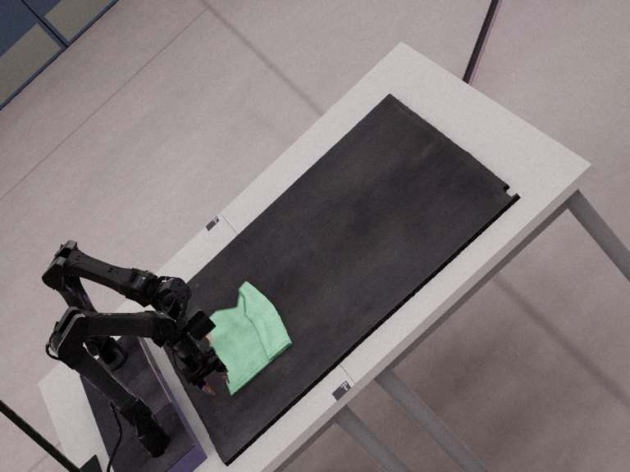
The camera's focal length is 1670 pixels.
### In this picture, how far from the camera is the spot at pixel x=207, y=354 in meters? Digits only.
4.30

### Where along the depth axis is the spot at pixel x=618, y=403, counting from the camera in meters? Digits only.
4.50

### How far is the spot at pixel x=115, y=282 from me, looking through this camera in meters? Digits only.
4.47

